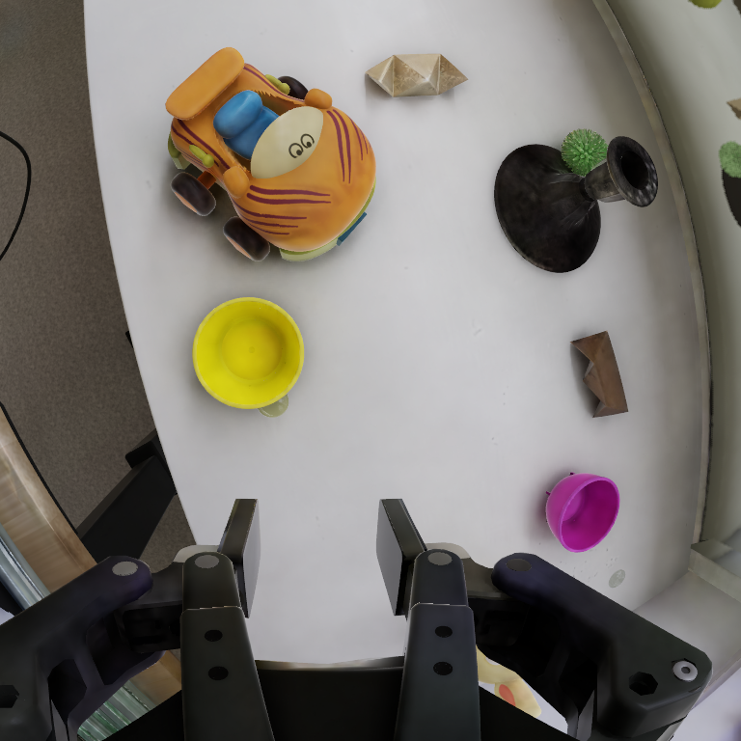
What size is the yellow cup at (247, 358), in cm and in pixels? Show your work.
True size ≈ 5.8 cm
Edges: (247, 297), (247, 408)
Apparent size = 408 - 297 = 111 px
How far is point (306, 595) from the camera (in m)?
0.276
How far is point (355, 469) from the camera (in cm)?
26.8
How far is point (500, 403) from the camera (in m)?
0.269
